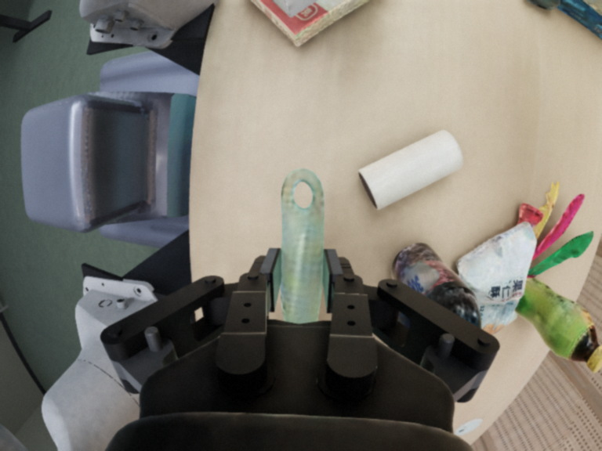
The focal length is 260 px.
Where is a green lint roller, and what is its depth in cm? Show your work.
Position in the image: (304, 269)
Opposite edges: (281, 245), (323, 246)
Size in pixels = sqrt((323 - 281)^2 + (246 - 245)^2) = 42 px
True size: about 2.5 cm
Distance from the camera = focal length * true size / size in pixels = 260 * 2.5 / 42 = 15.5 cm
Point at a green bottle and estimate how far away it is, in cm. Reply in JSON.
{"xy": [549, 316], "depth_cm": 21.2}
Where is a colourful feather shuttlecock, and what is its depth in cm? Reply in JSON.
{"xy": [569, 250], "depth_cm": 22.9}
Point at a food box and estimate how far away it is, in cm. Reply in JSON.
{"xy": [321, 19], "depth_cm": 19.8}
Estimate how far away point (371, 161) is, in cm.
26.2
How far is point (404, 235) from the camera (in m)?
0.283
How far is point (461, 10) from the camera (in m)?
0.197
